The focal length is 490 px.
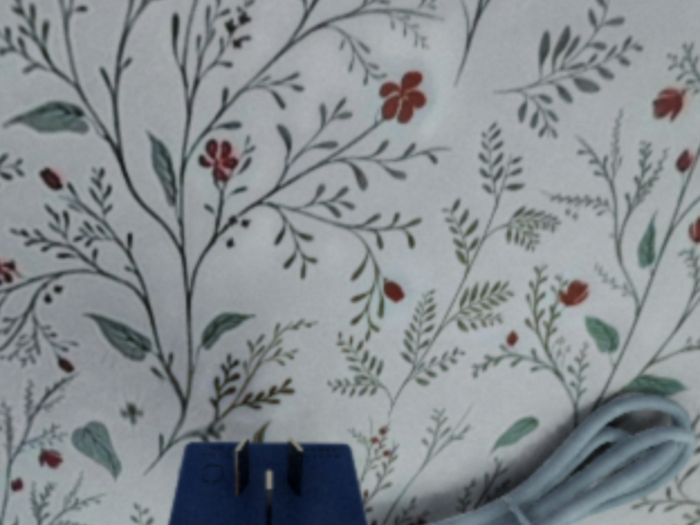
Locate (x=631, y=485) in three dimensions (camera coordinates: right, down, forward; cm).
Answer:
(11.8, 10.3, 24.0)

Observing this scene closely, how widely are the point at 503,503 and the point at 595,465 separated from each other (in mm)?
44

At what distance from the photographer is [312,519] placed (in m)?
0.14

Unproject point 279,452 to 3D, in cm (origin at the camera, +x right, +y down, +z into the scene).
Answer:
(-2.7, 6.8, 16.2)

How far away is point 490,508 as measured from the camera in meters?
0.24

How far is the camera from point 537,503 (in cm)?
24.3

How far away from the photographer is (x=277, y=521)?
137 mm

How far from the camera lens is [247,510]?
0.14 meters

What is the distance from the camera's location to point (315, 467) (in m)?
0.16

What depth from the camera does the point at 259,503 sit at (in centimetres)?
14.1

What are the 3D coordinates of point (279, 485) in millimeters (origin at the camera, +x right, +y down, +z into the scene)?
(-25, 73, 149)

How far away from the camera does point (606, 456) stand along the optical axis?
0.25 m

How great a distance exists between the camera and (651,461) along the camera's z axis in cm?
24.2
